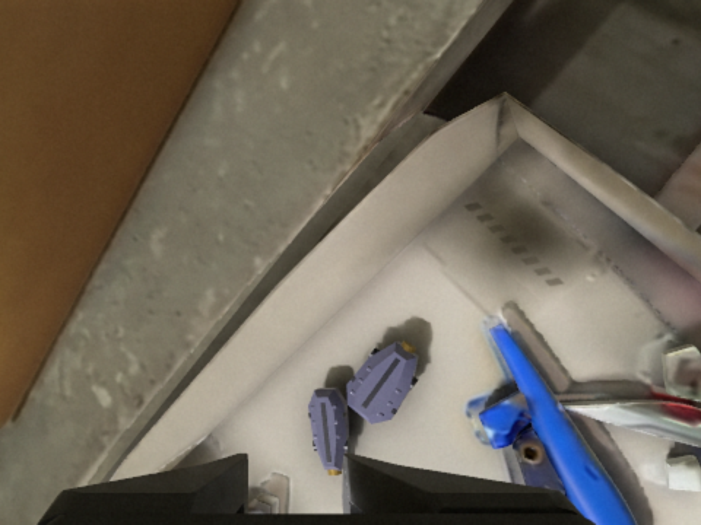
alignment offset from the gripper's centerline to the off-white angular chunk at [679, 366]	right by 104 mm; up by 26 mm
the spot at pixel [361, 413] horizontal offset from tool tip	right by 23 mm
side shift to align with the off-white squarish block at [690, 474]	right by 107 mm
